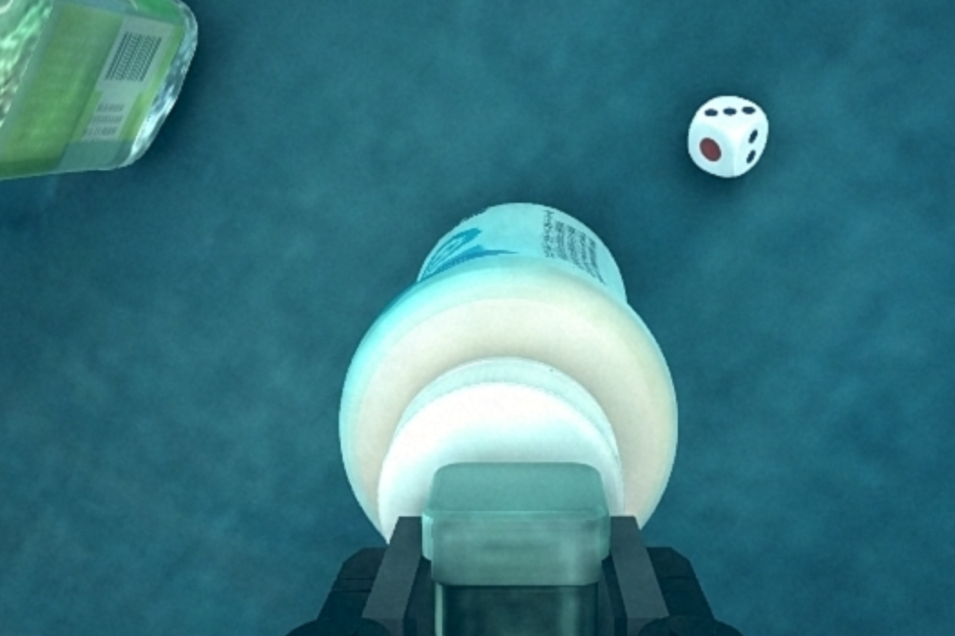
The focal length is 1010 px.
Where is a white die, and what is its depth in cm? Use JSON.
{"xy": [736, 125], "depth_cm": 28.8}
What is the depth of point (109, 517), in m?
0.34
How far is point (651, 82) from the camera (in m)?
0.31
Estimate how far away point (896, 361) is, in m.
0.33
